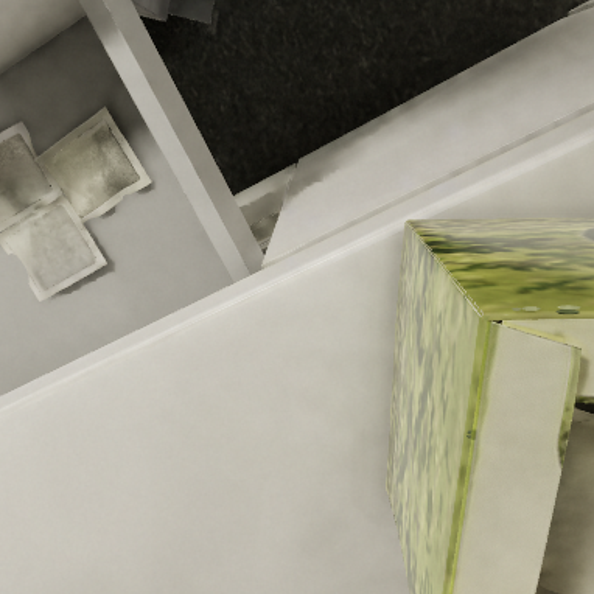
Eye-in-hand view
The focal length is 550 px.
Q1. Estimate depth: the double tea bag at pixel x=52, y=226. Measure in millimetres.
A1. 429 mm

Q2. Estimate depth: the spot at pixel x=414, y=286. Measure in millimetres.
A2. 208 mm

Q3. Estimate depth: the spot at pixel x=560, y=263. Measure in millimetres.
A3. 159 mm

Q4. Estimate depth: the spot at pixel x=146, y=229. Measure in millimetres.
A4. 437 mm

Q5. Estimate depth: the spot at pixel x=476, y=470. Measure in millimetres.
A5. 136 mm

